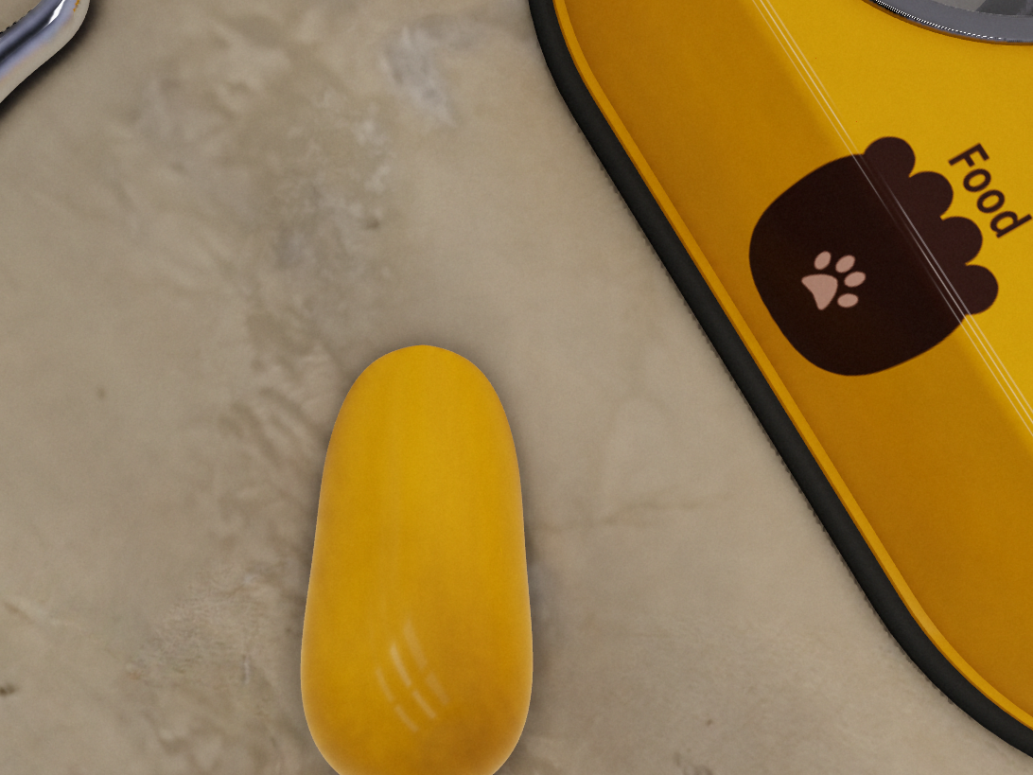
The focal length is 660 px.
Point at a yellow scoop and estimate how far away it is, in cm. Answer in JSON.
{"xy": [441, 518], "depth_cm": 15.7}
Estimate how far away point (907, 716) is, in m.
0.184
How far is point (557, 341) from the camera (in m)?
0.191
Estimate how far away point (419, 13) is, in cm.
19.8
